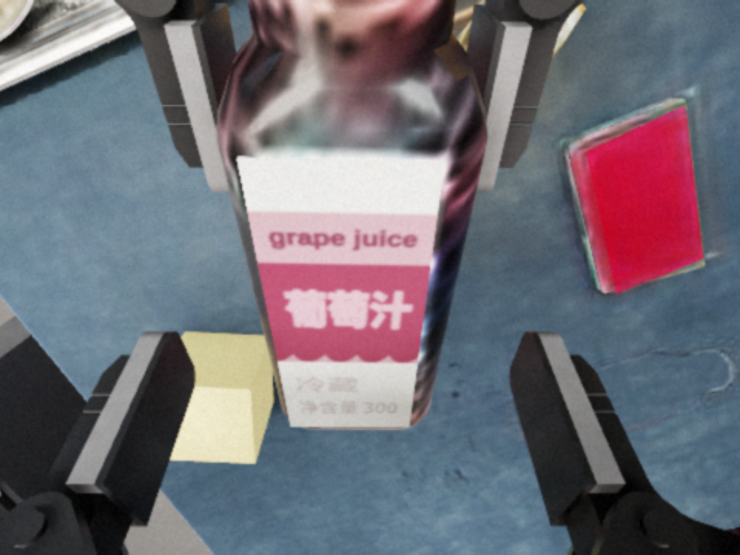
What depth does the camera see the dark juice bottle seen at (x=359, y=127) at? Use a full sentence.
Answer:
Looking through the camera, the dark juice bottle seen at (x=359, y=127) is about 78 mm away.
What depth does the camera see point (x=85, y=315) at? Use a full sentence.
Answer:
Looking through the camera, point (x=85, y=315) is about 337 mm away.
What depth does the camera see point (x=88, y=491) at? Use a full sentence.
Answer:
Looking through the camera, point (x=88, y=491) is about 75 mm away.
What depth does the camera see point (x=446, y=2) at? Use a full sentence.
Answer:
Looking through the camera, point (x=446, y=2) is about 75 mm away.
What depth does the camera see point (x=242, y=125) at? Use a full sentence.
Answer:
Looking through the camera, point (x=242, y=125) is about 79 mm away.
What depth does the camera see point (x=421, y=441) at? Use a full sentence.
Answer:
Looking through the camera, point (x=421, y=441) is about 396 mm away.
